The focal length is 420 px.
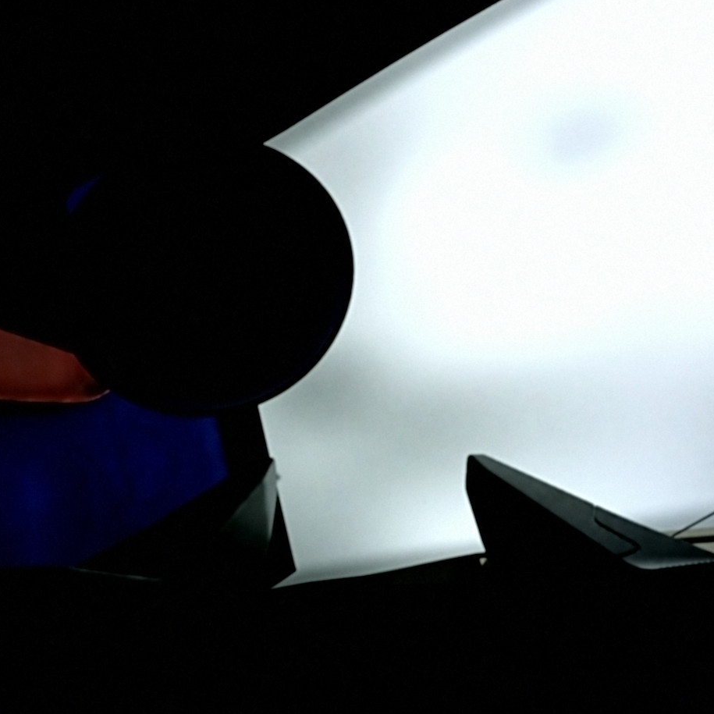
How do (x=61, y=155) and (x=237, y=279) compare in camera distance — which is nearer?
(x=61, y=155)

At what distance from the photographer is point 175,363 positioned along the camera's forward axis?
25.4cm

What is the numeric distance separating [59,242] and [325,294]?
13.5cm

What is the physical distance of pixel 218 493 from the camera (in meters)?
0.081

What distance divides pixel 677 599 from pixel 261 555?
7.2 centimetres

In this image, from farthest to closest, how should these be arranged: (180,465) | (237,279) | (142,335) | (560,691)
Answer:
(180,465) > (237,279) > (142,335) > (560,691)

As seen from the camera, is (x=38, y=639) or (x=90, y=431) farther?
(x=90, y=431)

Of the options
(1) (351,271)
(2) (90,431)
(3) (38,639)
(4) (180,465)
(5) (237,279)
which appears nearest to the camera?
(3) (38,639)

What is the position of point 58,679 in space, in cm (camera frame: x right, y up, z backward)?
(-2.6, -2.8, -3.6)

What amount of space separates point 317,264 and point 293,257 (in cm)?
2.2

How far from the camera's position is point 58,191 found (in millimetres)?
171

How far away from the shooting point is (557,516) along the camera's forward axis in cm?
7.2

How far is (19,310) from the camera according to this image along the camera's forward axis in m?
0.186

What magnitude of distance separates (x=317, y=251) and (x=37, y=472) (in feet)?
0.939

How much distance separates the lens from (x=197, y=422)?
1.533 ft

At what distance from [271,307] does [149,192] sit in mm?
96

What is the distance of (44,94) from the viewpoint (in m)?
0.127

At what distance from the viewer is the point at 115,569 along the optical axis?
0.181 feet

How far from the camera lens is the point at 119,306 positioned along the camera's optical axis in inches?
9.56

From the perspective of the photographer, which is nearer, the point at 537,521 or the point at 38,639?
the point at 38,639

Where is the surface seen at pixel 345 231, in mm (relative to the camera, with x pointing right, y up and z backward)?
(-6, 64, -217)

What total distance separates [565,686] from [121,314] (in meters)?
0.256

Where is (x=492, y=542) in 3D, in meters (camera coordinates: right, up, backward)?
(0.029, -0.040, -0.093)
